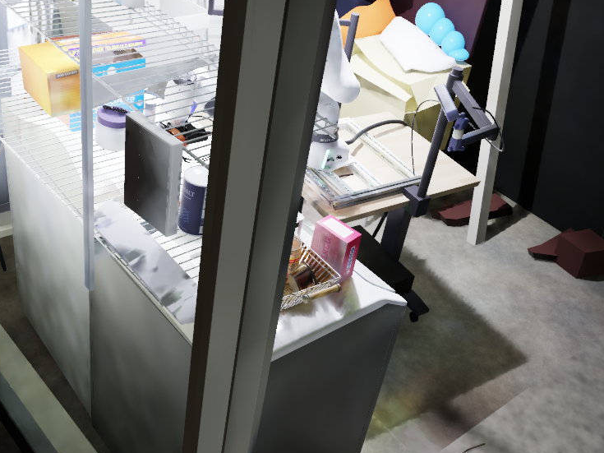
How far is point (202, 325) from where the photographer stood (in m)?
0.974

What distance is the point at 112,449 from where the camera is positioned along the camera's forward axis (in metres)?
2.487

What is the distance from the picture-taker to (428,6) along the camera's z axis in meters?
3.636

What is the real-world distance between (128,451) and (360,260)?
1.317 meters

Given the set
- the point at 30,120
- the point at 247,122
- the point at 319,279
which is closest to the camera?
the point at 247,122

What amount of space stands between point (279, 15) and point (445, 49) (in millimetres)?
3054

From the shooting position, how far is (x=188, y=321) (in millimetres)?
1369

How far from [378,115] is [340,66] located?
819 millimetres

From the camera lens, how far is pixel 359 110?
3698 millimetres

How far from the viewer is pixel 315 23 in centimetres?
81.1

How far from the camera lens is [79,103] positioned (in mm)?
1951

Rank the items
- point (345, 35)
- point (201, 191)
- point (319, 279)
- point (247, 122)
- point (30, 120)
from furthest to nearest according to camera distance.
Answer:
point (345, 35)
point (30, 120)
point (319, 279)
point (201, 191)
point (247, 122)

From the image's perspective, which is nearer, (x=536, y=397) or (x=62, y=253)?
(x=62, y=253)

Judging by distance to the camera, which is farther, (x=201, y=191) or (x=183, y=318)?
(x=201, y=191)

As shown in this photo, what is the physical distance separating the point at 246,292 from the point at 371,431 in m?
1.971

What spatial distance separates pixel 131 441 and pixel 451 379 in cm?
141.8

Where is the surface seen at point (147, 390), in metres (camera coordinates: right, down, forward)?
(-0.449, 0.478, 2.089)

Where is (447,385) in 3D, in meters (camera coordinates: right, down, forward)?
(0.627, 0.683, 3.042)

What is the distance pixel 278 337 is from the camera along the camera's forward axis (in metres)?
1.821

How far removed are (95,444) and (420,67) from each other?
2.205 metres

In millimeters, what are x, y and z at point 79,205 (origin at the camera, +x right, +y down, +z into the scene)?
(-658, -61, 2127)

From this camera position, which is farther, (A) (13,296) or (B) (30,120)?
(A) (13,296)

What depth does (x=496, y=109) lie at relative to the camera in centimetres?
358.6
